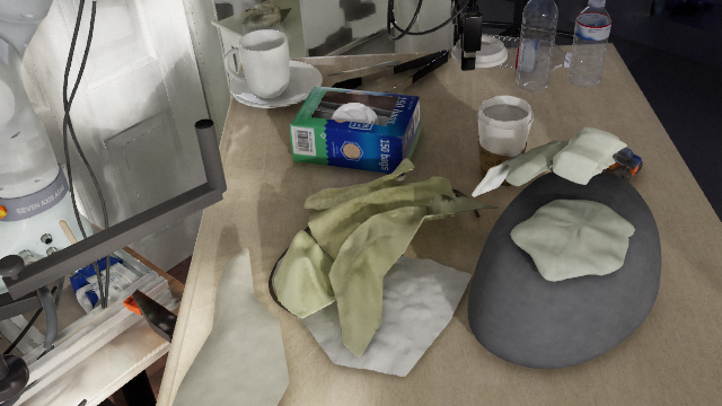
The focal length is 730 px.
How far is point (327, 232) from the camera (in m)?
1.033
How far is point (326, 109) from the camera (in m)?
1.270
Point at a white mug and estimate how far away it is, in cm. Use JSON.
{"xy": [264, 52], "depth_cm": 133.6}
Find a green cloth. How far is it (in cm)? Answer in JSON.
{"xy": [373, 220], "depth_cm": 101.0}
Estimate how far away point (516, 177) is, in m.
0.874
